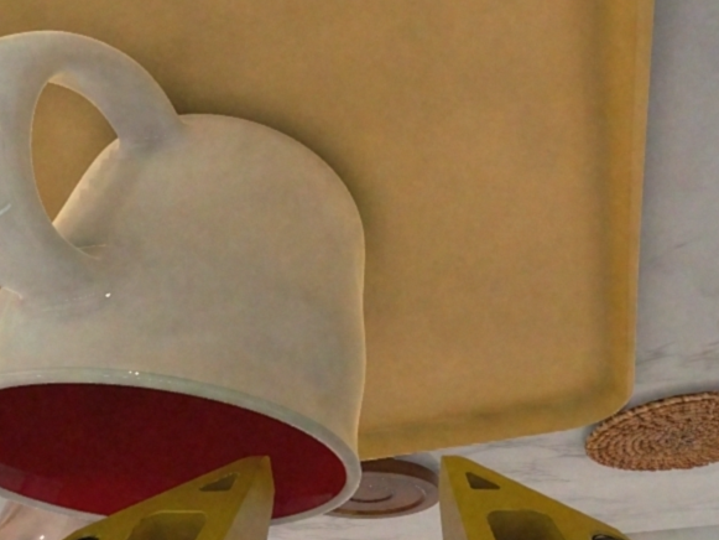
Question: The brown woven round coaster near <670, 437>, left or right of the fingertips, and how much? Roughly is fine. Tell me briefly.
Answer: About 7 inches right.

Question: By how much, and which way, is the spot at <661, 374> off to the side of the gripper? Roughly is fine. Tell me briefly.
Answer: Maybe 6 inches right.

Question: Left or right of the gripper: the spot at <675, 250>? Answer in a sentence.
Answer: It's right for the spot at <675, 250>.

Question: How far must you still advance to be level with the brown woven round coaster near <670, 437>? Roughly is fine. Tell me briefly.
Answer: Close to 5 inches.

Question: Would the hand remain short of the spot at <661, 374> following a 2.3 inches forward move along its axis? Answer yes or no.
Answer: yes

